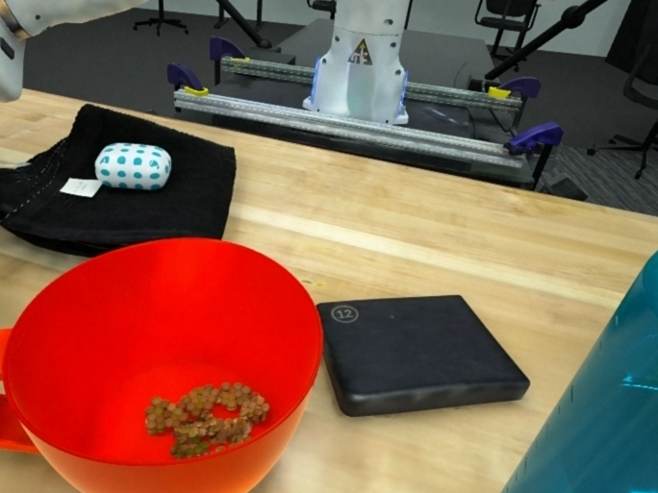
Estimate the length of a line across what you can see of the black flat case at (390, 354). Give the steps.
Actual size ≈ 12.1 cm
Opposite edges: (324, 361), (501, 345)
Apparent size = √((501 − 324)² + (361 − 345)²) = 178 px
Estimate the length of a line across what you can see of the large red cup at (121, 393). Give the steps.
Actual size ≈ 13.8 cm
Opposite edges: (77, 489), (194, 238)
Apparent size = √((194 − 77)² + (489 − 238)²) = 277 px
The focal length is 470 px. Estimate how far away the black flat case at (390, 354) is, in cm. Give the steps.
Depth = focal length × actual size ÷ apparent size = 470 × 12.1 ÷ 178 = 31.9 cm
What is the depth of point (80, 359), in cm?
25.7
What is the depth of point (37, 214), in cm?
35.7
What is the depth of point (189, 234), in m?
0.359
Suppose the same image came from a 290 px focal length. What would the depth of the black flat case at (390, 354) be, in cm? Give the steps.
Depth = focal length × actual size ÷ apparent size = 290 × 12.1 ÷ 178 = 19.7 cm
